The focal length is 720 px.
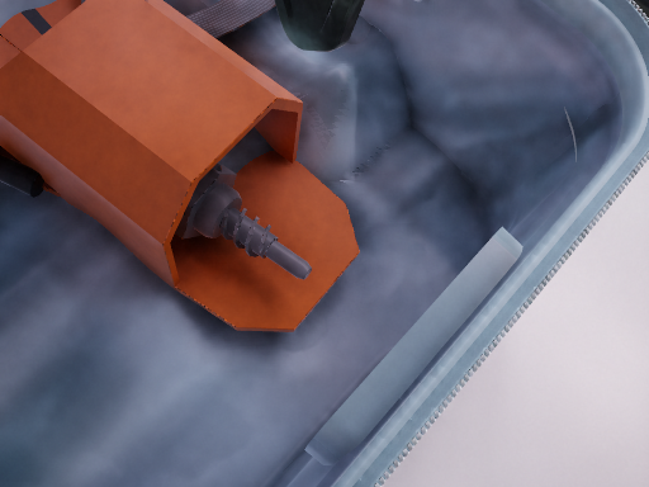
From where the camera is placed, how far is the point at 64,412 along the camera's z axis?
0.276 metres

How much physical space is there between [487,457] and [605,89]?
15.4cm

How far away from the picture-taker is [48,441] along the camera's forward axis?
0.271 meters

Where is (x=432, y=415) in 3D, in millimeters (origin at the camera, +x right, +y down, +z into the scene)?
(27, 43, 179)

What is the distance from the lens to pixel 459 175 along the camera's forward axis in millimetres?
336

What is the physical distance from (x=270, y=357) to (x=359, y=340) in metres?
0.038

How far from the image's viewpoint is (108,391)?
11.04 inches

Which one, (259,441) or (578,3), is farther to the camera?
(259,441)

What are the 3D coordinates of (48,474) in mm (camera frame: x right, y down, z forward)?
(-102, 86, 267)

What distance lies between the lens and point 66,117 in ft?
0.816

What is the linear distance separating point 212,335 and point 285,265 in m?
0.048

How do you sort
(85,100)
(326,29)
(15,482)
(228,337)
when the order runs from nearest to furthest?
1. (326,29)
2. (85,100)
3. (15,482)
4. (228,337)

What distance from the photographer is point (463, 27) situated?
0.939 feet

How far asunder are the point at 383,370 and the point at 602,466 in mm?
149

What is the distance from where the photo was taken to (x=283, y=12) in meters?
0.144

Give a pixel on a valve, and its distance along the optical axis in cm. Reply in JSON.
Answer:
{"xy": [217, 199], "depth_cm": 27.6}

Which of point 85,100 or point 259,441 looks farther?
point 259,441

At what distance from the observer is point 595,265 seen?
340mm
